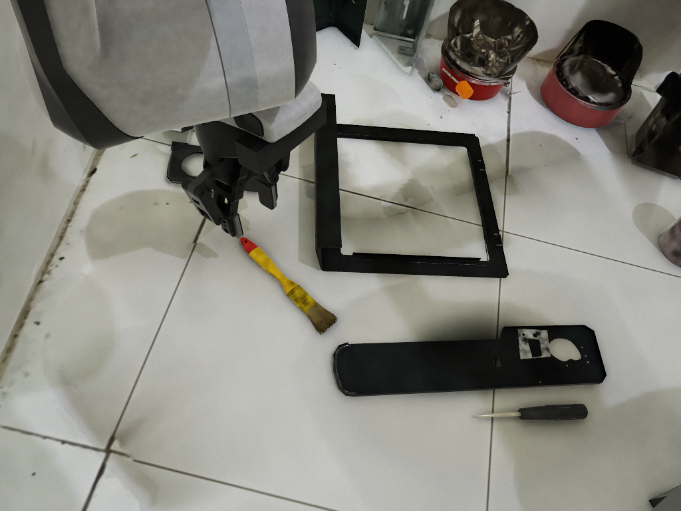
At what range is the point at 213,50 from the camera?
1.041ft

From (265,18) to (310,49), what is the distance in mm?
39

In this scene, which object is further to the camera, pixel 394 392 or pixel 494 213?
pixel 494 213

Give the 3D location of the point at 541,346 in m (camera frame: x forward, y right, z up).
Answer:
(0.683, 0.253, -0.115)

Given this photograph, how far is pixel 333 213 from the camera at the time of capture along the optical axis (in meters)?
0.67

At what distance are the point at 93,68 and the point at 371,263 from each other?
0.47 meters

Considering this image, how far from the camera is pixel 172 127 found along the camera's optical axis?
354 millimetres

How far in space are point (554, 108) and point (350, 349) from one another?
57.0 cm

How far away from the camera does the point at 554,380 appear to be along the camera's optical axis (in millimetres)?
663

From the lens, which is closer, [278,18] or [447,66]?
[278,18]

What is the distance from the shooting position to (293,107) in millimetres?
439

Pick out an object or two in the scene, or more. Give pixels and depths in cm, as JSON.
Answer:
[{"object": "mini stove", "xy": [481, 49], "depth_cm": 86.6}, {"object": "dark plate", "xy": [181, 148], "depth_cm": 76.2}, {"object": "black handled screwdriver", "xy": [577, 409], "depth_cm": 63.0}, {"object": "long black panel", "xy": [367, 360], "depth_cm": 64.2}]

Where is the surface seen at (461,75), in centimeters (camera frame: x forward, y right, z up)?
(86.9, 19.4, 28.9)

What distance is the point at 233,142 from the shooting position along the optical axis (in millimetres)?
488

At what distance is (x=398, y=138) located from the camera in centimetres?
82.8

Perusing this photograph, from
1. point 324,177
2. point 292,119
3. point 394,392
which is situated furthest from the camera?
point 324,177

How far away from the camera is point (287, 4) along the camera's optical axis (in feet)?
1.06

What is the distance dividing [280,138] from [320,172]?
0.26m
